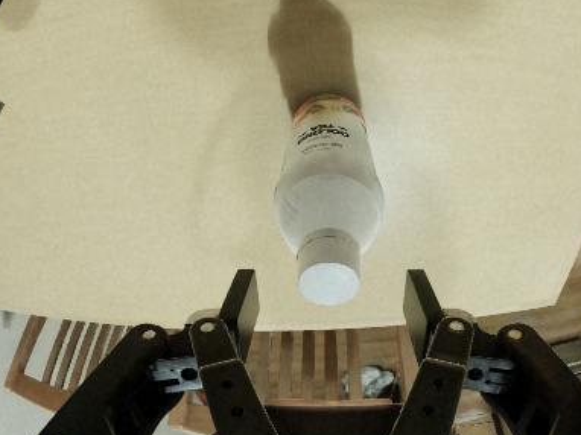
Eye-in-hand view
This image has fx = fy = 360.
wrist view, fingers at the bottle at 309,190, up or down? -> Up in the wrist-cam view.
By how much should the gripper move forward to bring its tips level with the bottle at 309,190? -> About 2 inches.
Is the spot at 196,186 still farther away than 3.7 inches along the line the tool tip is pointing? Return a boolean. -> true
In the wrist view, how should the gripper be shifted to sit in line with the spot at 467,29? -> Move 5 inches to the right and 6 inches up.
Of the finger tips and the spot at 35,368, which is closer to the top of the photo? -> The finger tips are closer to the top edge than the spot at 35,368.
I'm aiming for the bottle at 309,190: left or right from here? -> left
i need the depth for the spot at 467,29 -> 11 inches or so.
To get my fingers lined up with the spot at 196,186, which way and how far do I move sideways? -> Just about 6 inches to the left.
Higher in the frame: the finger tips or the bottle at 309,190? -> In the frame, the bottle at 309,190 appears higher than the finger tips.
